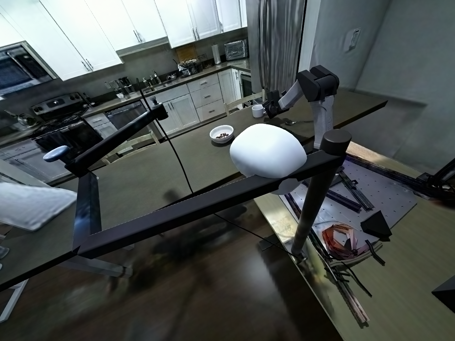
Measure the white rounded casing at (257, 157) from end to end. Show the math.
True size ≈ 8.8 cm
Edges: (239, 170), (292, 135)
Size in the image = sqrt((292 - 239)^2 + (170 - 135)^2) = 64 px
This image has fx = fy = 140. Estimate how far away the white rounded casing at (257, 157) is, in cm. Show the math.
Distance from the camera = focal length * true size / size in the image = 140 * 8.8 / 64 = 19.2 cm
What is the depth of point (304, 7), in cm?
105.7
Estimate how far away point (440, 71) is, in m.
1.06
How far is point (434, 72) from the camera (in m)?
1.08
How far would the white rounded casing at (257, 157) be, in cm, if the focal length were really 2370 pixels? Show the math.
Distance from the camera = focal length * true size / size in the image = 2370 * 8.8 / 64 = 325.9 cm
